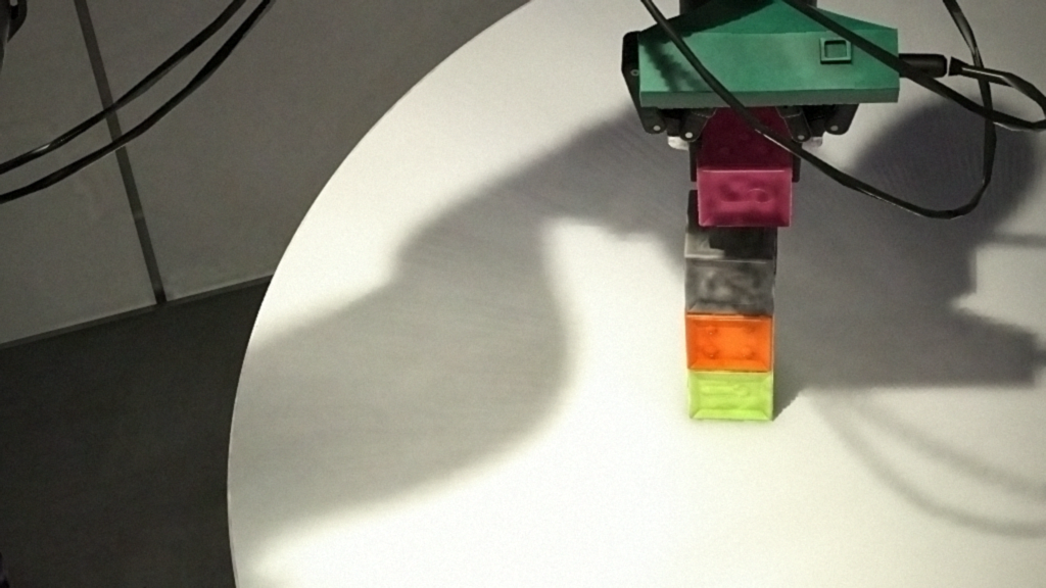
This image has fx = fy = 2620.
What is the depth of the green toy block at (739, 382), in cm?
164.5
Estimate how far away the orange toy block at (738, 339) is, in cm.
160.8
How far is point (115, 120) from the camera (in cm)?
252.9
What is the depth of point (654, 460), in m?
1.667
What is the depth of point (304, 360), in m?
1.737
